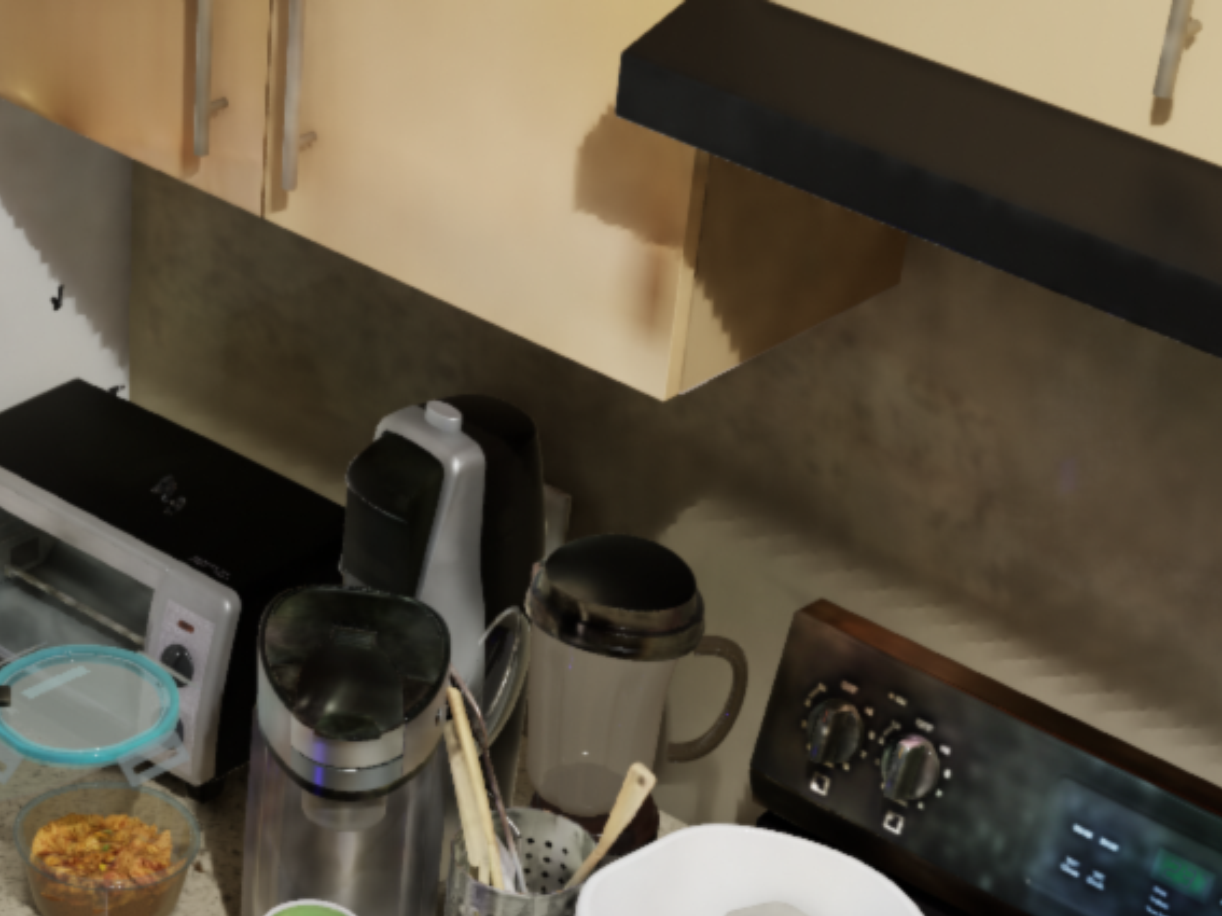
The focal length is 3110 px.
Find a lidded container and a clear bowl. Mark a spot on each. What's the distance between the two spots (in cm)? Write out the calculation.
Lidded container: pixel (600, 589), depth ≈ 242.7 cm
Clear bowl: pixel (123, 899), depth ≈ 258.7 cm
Gap across the image ≈ 46.0 cm
Depth gap = 258.7 − 242.7 = 16.0 cm
Distance = √(gap across the image² + depth gap²) = √(46.0² + 16.0²) = 48.7 cm
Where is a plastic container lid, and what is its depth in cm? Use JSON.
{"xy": [72, 705], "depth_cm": 259.0}
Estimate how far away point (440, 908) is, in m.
2.699
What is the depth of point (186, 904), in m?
2.677
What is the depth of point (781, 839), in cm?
248.8
